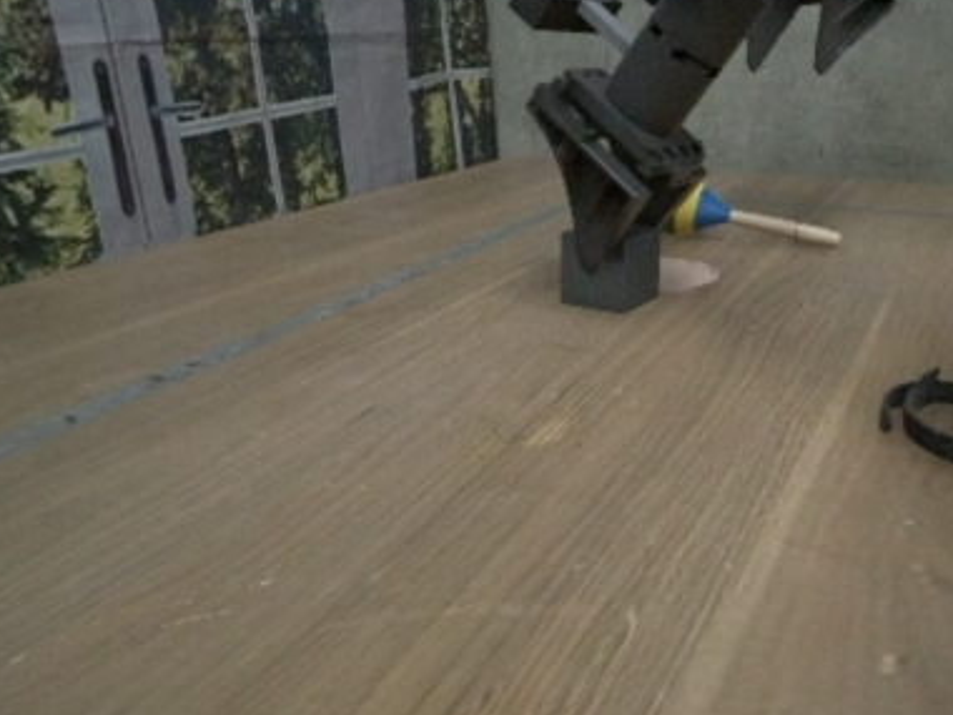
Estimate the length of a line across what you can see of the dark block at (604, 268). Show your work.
Physical size ~ 7.1 cm
Endpoints: (561, 268), (659, 268)
Size in the image = 659 - 561 = 98 px
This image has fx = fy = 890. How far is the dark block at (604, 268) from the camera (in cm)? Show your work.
Distance = focal length * physical size / size in the image = 890 * 7.1 / 98 = 64.5 cm
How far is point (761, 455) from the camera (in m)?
0.42
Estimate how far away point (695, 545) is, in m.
0.34
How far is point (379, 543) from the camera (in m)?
0.34
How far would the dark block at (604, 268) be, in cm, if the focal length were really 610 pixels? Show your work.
Distance = focal length * physical size / size in the image = 610 * 7.1 / 98 = 44.2 cm
